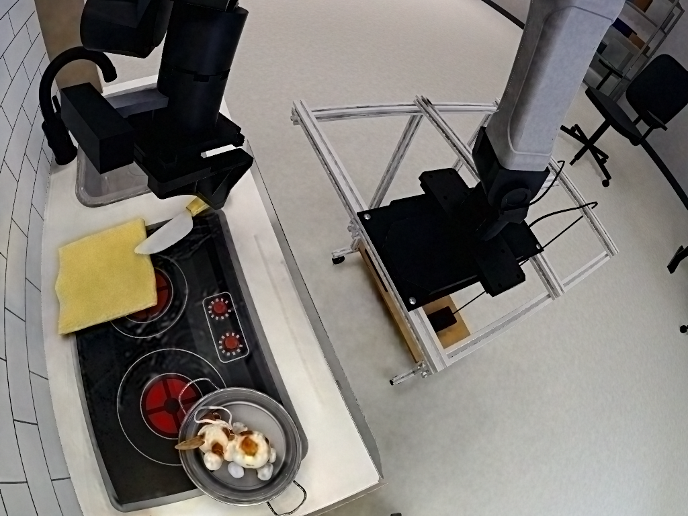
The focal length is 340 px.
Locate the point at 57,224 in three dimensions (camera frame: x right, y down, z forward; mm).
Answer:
(-344, -41, 310)

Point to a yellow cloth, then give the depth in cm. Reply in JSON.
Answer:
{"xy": [108, 261], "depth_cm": 29.8}

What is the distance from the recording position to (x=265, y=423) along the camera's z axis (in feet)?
0.886

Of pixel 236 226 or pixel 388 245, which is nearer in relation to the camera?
pixel 236 226

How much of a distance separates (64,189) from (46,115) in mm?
102

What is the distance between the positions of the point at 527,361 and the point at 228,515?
48.56 inches

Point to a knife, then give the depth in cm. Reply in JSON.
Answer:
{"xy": [169, 238], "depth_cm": 32.6}

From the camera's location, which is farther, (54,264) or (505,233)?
(505,233)

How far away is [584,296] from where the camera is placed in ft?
4.567

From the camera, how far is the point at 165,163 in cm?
21.9

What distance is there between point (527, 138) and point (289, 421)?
32.4 cm

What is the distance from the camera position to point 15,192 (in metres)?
0.240

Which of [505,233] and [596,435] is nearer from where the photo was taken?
[505,233]

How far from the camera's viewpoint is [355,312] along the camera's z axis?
1.093m

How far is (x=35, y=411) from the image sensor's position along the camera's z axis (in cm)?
18.9

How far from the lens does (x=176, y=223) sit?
33.7 cm

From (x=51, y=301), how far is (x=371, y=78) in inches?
78.05

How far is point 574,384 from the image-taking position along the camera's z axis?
1.138 m

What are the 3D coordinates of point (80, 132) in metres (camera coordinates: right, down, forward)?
(-0.173, -0.082, 0.168)
